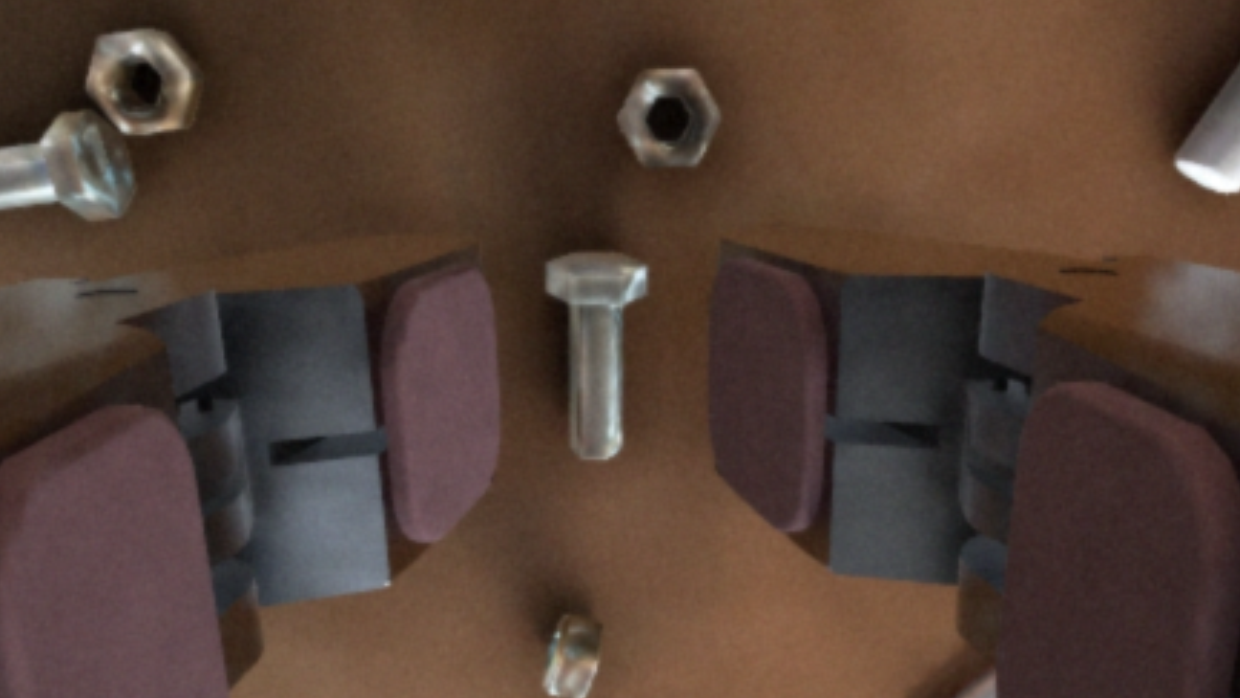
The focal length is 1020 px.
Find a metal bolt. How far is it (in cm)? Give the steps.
Location: (589, 303)
Opposite edges: (595, 252), (595, 458)
Size in the image = 458 - 252 = 206 px
Real size: about 3.2 cm
Distance from the camera = focal length * real size / size in the image = 1020 * 3.2 / 206 = 15.8 cm
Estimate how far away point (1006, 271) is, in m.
0.093
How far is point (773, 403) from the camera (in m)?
0.116
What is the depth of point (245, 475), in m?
0.100
